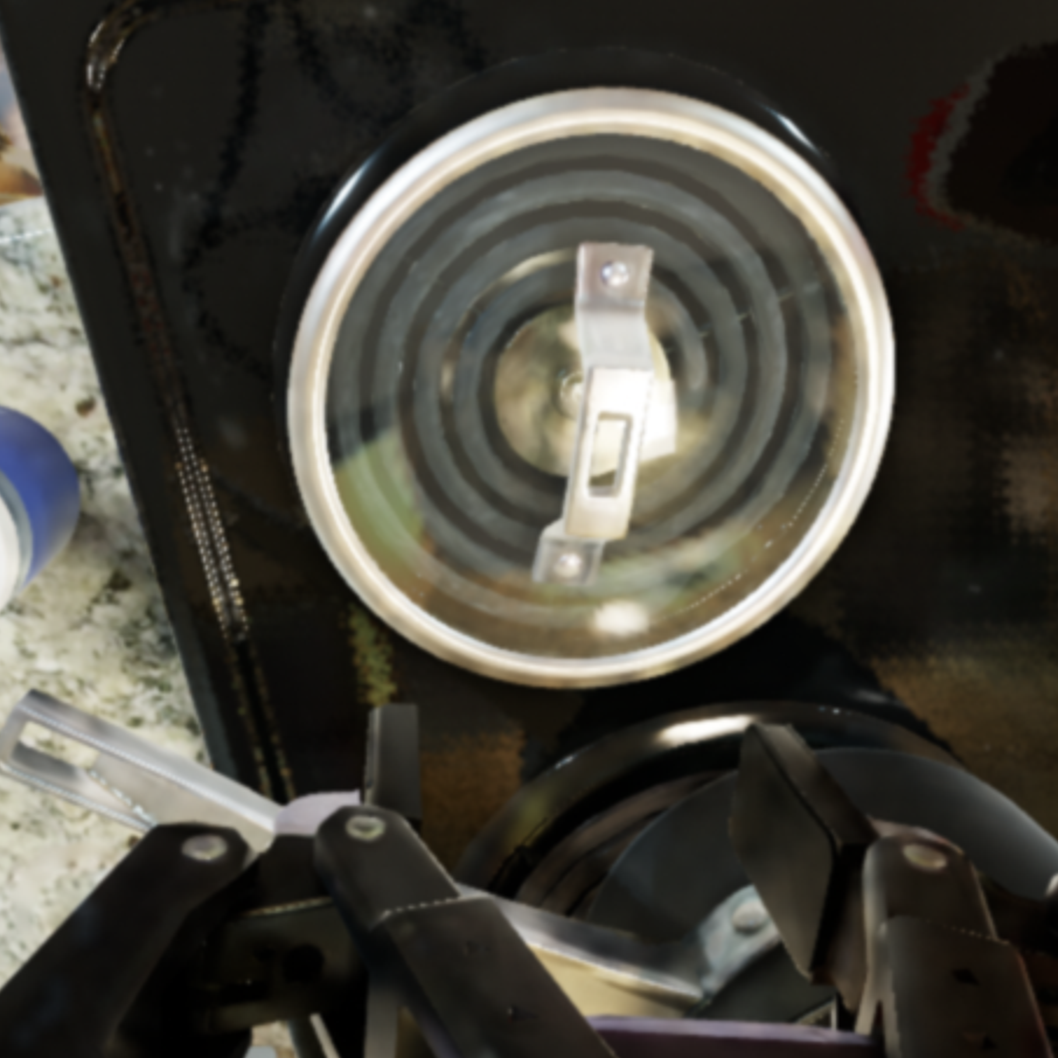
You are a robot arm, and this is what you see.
Operator: The glass lid @ (521, 344) less wide than 25 cm? Answer yes or no.
Robot: Yes.
